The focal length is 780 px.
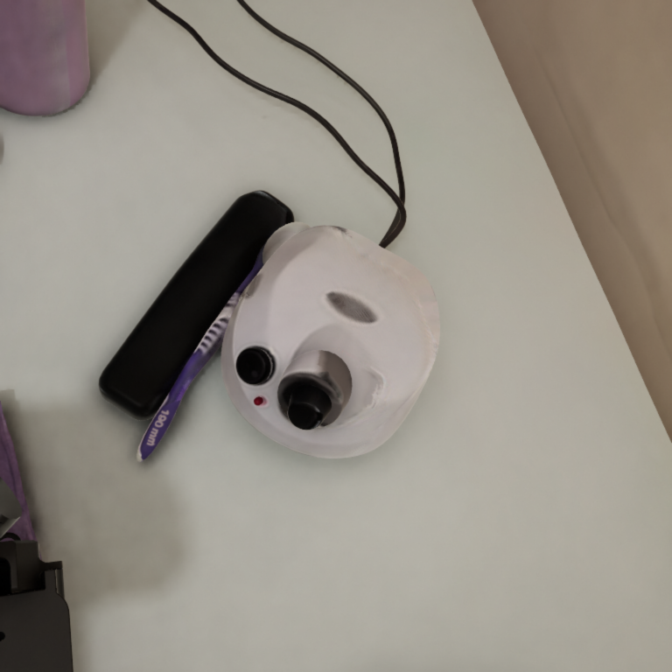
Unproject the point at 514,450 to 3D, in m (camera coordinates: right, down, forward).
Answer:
(0.129, 0.083, 0.568)

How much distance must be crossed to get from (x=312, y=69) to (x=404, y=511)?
37.1 cm

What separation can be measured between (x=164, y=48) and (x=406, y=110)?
8.07 inches

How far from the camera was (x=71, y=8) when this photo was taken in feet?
1.669

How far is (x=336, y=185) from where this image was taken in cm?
62.0

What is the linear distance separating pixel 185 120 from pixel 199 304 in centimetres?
16.9

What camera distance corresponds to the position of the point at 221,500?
1.670 feet

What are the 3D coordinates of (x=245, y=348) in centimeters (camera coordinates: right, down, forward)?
(-5.5, 0.8, 47.6)

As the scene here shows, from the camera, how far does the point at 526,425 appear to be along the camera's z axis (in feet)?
1.897

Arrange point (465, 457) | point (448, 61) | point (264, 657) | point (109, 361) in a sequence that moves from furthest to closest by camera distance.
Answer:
1. point (448, 61)
2. point (465, 457)
3. point (109, 361)
4. point (264, 657)

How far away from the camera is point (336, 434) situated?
18.93 inches

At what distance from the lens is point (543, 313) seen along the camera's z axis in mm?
618

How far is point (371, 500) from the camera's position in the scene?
1.742 feet

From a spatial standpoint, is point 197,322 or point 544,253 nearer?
point 197,322

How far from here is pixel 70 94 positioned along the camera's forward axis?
0.576 meters

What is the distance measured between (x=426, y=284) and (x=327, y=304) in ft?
0.229

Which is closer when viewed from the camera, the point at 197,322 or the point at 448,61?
the point at 197,322
